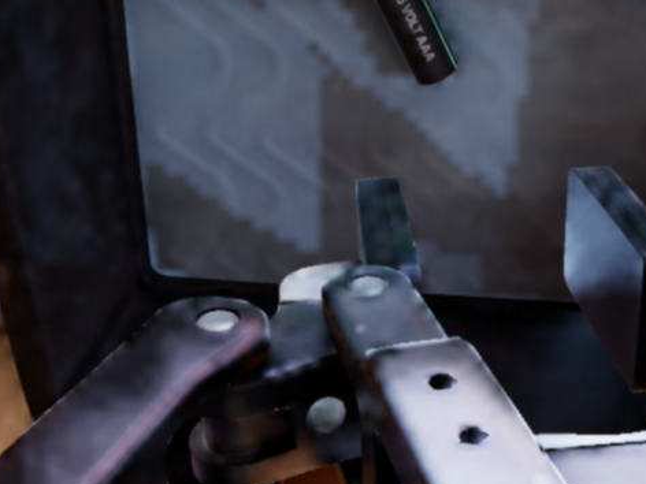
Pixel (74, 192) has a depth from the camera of 23.4 centimeters.
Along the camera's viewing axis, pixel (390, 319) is 11.3 centimeters out.
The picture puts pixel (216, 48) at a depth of 23.3 centimeters.
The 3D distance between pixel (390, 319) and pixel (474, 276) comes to 16.2 centimeters.
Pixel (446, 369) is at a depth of 9.5 centimeters.
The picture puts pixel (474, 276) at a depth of 27.2 centimeters.
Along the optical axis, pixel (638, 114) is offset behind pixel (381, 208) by 8.5 centimeters.
